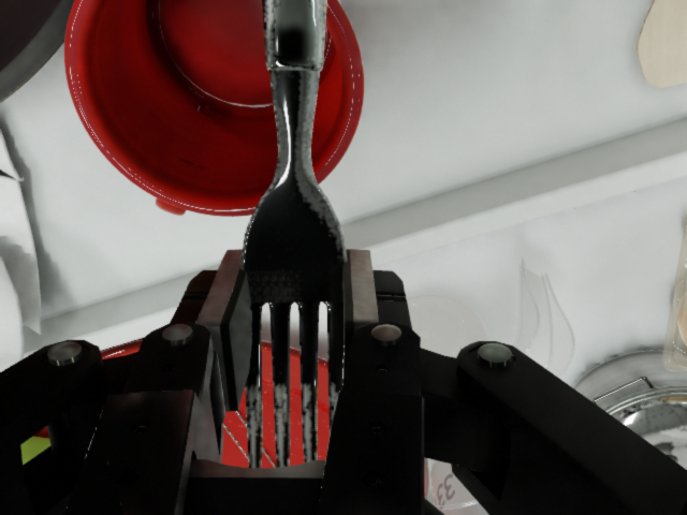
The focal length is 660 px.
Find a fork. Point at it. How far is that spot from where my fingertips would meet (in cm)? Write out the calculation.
Where the fingertips would meet: at (298, 286), depth ≈ 16.2 cm
Fork: at (304, 222), depth ≈ 14.4 cm
Forward = object depth - fingertip depth = 14.4 - 16.2 = -1.8 cm
Right of the fingertips ≈ 0.2 cm
Down from the fingertips ≈ -1.5 cm
Distance = sqrt(forward^2 + right^2 + down^2) = sqrt((-1.8)^2 + 0.2^2 + (-1.5)^2) = 2.4 cm
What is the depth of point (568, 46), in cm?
27.6
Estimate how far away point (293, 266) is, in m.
0.146
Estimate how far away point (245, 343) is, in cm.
13.8
